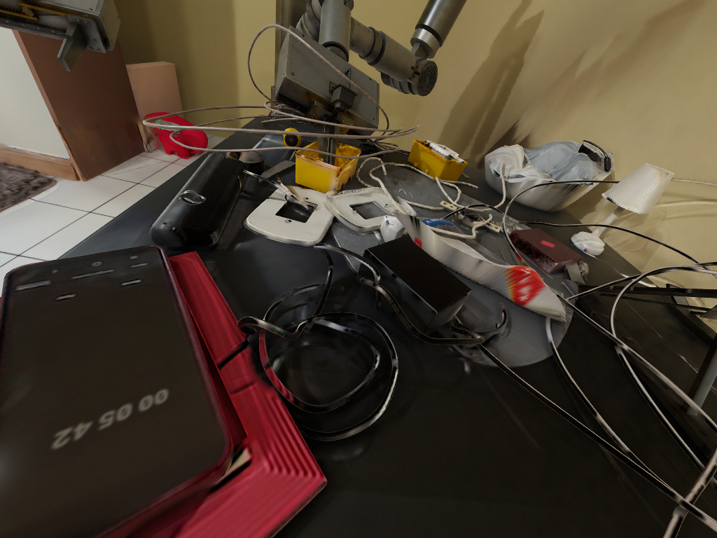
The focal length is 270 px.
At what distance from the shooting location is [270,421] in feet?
0.457

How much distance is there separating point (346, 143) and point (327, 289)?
47.1 cm

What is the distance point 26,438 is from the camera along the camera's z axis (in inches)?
4.06

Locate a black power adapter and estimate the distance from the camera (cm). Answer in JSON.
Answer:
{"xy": [417, 281], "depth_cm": 21.4}

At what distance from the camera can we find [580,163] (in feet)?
1.674

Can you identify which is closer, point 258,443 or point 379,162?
point 258,443

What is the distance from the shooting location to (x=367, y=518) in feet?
0.426

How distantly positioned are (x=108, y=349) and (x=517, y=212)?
580 mm

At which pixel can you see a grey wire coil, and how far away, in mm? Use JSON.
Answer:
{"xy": [161, 126], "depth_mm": 236}

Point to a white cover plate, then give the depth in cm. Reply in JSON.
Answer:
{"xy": [287, 228], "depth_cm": 28.6}

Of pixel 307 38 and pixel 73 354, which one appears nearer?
pixel 73 354

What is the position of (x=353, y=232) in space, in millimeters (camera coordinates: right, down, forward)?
(-5, -44, 316)

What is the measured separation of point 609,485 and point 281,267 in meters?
0.279

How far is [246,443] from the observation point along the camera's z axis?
0.426 ft

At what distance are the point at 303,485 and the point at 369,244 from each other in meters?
0.224

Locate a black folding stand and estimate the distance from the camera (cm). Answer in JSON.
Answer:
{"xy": [704, 378], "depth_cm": 21.0}

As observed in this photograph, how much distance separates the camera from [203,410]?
0.123 metres

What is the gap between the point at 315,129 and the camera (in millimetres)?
606

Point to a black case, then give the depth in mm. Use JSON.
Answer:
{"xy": [193, 223], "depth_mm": 230}

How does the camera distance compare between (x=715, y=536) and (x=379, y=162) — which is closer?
(x=715, y=536)

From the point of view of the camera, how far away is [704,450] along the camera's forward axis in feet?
0.645

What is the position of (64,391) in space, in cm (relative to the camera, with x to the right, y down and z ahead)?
(-12.9, 5.4, 11.7)
